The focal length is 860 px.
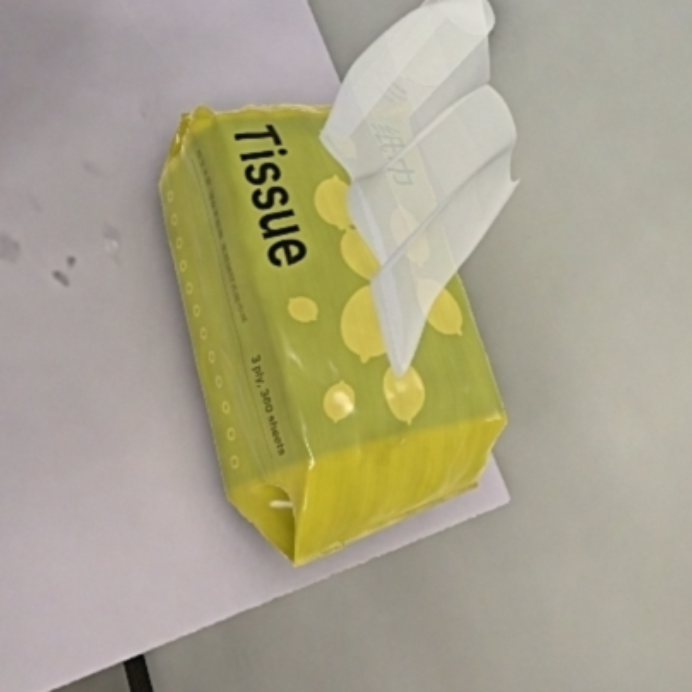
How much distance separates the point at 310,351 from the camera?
0.329 meters

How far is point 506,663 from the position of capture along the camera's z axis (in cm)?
48.3

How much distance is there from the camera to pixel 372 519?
0.349 metres

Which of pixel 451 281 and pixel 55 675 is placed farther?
pixel 451 281

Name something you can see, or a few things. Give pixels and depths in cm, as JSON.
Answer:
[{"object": "yellow-green tissue pack", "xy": [298, 365], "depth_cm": 32.9}]

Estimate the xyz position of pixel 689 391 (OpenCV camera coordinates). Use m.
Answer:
(0.137, 0.017, 0.353)

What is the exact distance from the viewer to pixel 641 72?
33.6 centimetres

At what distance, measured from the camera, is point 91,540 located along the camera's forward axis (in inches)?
13.31

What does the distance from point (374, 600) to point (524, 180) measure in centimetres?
30.5

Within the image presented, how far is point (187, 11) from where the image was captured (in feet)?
1.481

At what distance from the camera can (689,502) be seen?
1.198ft

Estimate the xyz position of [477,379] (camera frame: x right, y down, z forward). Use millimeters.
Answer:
(54, 13, 364)

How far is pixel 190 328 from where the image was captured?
14.94 inches

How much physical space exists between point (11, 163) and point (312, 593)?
393mm

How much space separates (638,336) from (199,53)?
264mm

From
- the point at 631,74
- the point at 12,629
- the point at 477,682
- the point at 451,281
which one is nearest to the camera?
the point at 12,629

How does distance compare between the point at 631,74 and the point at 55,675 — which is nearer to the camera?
the point at 55,675

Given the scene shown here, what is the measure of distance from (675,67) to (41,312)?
0.272 m
